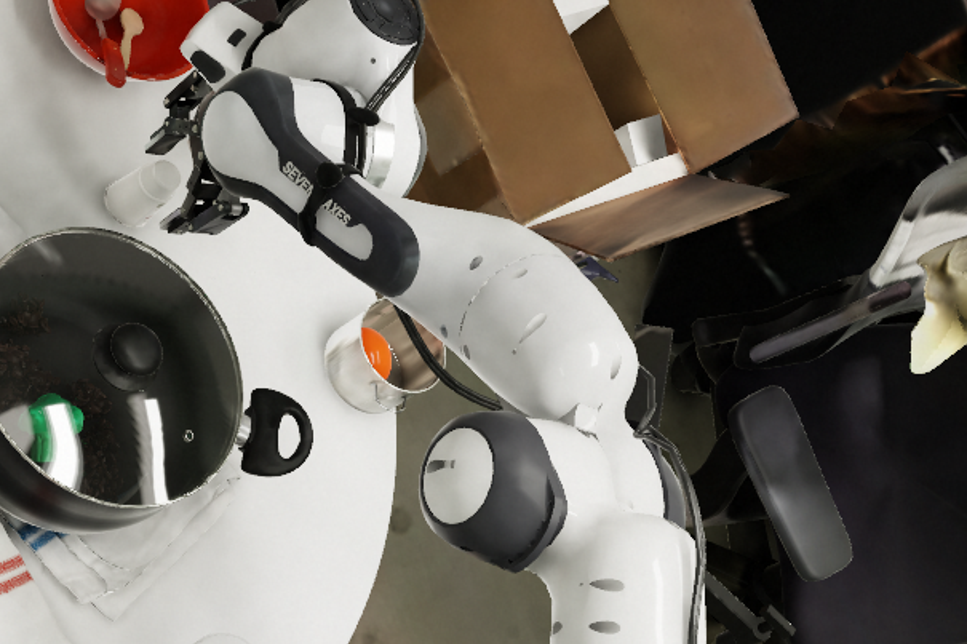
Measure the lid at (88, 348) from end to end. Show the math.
True size ≈ 24.5 cm
Endpoints: (0, 259), (215, 475)
Apparent size = sqrt((215 - 0)^2 + (475 - 259)^2) = 305 px
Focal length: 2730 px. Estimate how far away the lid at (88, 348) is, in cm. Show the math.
Distance from the camera = focal length * true size / apparent size = 2730 * 24.5 / 305 = 219.3 cm
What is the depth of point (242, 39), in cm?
224.3
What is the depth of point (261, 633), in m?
2.37
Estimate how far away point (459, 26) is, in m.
2.69
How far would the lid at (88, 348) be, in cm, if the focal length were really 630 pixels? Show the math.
Distance from the camera = focal length * true size / apparent size = 630 * 24.5 / 305 = 50.6 cm
